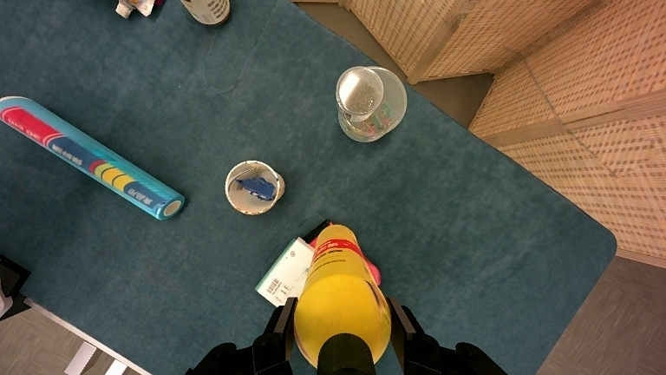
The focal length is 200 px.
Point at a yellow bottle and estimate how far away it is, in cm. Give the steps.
Position in the image: (331, 299)
Opposite edges: (300, 296), (384, 296)
Span in the image = 384 − 300 = 84 px
Physical span ≈ 5.3 cm
Distance from the camera = focal length × physical span / span in the image = 200 × 5.3 / 84 = 12.6 cm
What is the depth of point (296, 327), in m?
0.121
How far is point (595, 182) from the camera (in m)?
0.630
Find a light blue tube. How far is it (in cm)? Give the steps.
Position in the image: (140, 190)
Opposite edges: (80, 169), (97, 142)
Span in the image = √((97 − 80)² + (169 − 142)²) = 32 px
Physical span ≈ 5.0 cm
Distance from the camera = focal length × physical span / span in the image = 200 × 5.0 / 32 = 31.2 cm
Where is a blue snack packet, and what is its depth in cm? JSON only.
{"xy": [260, 185], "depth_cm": 29.1}
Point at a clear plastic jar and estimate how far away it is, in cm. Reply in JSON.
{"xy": [349, 131], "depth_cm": 33.4}
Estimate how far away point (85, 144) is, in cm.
31.3
